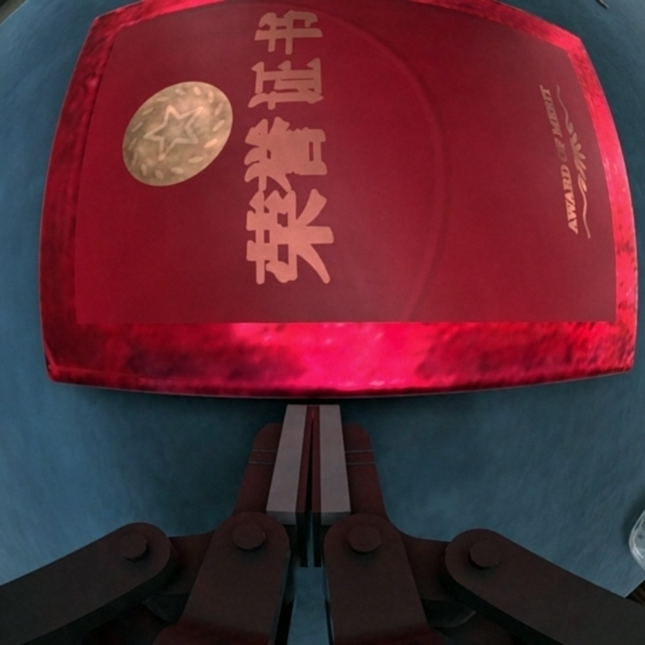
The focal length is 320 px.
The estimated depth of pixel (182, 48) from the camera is 2.7 inches.
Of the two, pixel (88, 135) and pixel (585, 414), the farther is pixel (585, 414).
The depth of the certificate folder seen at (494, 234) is 2.9 inches.
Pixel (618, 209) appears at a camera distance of 2.9 inches.
